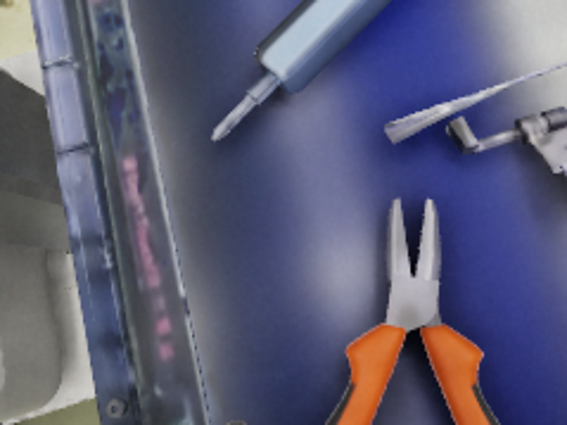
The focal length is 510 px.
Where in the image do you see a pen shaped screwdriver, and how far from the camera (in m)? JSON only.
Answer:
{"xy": [283, 60], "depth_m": 0.162}

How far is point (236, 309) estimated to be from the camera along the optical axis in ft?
0.554

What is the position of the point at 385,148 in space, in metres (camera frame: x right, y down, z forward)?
(0.035, -0.021, 0.166)

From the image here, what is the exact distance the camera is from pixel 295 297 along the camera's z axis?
0.542 ft

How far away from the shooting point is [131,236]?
7.08 inches

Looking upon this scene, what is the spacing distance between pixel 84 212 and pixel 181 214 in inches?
1.31

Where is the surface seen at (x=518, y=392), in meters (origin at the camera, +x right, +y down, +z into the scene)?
(0.071, 0.053, 0.147)

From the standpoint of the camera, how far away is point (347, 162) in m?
0.168

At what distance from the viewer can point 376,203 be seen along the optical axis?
0.164 m

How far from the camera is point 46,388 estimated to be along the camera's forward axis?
70.0 centimetres

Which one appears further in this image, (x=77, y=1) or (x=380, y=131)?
(x=77, y=1)

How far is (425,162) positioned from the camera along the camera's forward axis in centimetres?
16.3

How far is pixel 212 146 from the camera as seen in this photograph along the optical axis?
0.587ft

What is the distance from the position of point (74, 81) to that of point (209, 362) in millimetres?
110

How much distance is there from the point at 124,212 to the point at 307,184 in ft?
0.200

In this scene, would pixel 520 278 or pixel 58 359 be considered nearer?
pixel 520 278

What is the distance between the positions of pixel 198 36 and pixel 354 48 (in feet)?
0.184
